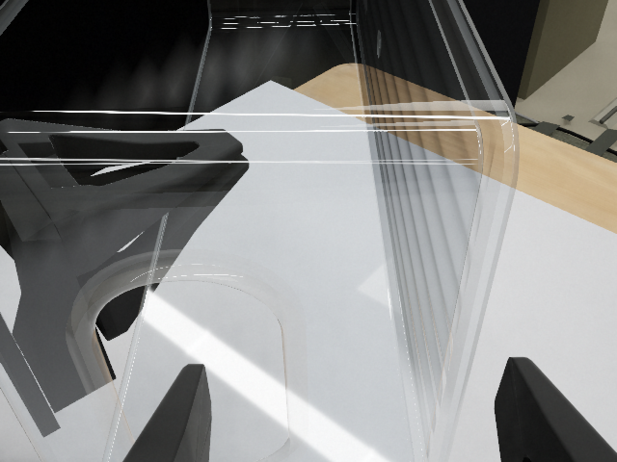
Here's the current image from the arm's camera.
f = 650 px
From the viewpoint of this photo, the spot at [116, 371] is 32.1 centimetres away.
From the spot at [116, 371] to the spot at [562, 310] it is 23.5 centimetres.
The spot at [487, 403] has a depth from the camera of 30.6 centimetres.
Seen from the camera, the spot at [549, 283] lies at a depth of 36.5 centimetres.
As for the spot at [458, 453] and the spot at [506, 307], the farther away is the spot at [506, 307].
